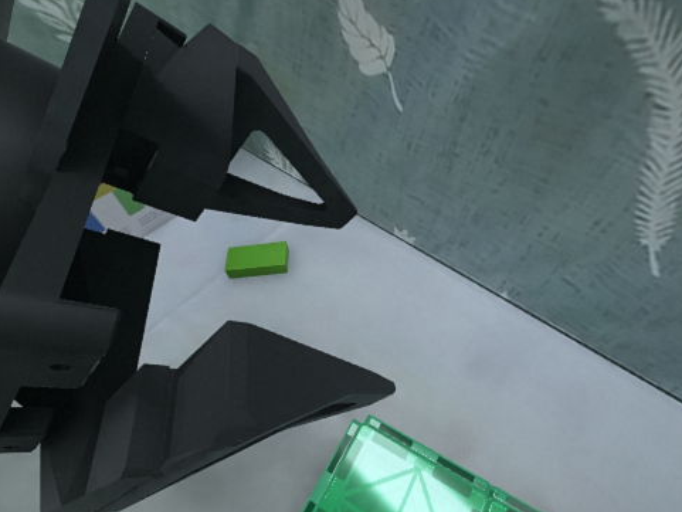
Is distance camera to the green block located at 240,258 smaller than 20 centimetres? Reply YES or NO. NO
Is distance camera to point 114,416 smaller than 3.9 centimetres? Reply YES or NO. NO
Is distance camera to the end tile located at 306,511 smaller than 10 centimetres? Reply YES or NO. NO
